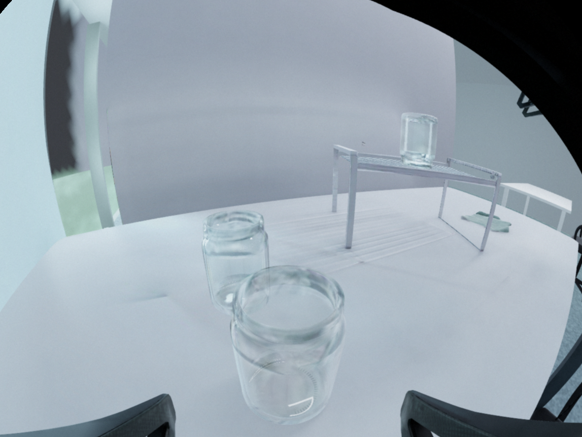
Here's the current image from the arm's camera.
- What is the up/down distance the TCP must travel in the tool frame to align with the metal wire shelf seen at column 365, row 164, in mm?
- Up 160 mm.
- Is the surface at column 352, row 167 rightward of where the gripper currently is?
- Yes.
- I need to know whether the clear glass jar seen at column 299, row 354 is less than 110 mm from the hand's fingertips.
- Yes.
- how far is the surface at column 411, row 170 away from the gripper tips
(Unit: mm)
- Around 422 mm.
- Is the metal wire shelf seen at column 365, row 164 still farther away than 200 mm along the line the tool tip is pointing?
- Yes.
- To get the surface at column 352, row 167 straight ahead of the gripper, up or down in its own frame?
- Up.
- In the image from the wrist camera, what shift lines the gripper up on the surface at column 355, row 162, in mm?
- Right 123 mm, up 163 mm.
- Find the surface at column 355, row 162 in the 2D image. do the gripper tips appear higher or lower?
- Lower.
